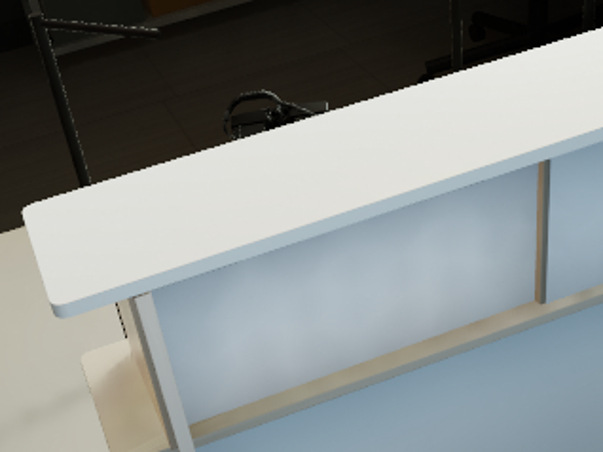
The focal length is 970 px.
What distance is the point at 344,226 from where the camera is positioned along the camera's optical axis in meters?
0.614

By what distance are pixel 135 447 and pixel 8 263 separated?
3.300 ft

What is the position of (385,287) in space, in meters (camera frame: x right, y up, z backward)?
(0.056, -0.041, -0.651)

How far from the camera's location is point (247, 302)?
61.4 centimetres

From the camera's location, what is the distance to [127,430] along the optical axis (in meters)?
0.647

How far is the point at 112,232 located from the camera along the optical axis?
60.2 centimetres

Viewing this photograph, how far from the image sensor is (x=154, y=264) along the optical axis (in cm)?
56.6

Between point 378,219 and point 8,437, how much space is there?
78.2 cm

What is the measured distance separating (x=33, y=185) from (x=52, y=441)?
160.2cm

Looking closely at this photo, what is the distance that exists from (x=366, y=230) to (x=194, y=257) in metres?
0.119

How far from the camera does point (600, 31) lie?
75.1 centimetres

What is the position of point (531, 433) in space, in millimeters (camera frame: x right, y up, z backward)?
(187, -169, -792)

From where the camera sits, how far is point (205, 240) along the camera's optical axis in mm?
581

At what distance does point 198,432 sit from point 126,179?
177 mm

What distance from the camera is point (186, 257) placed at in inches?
22.37

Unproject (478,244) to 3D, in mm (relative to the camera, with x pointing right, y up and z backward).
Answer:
(119, -13, -663)

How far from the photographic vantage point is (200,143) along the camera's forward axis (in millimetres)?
2768

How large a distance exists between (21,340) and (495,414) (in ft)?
2.741
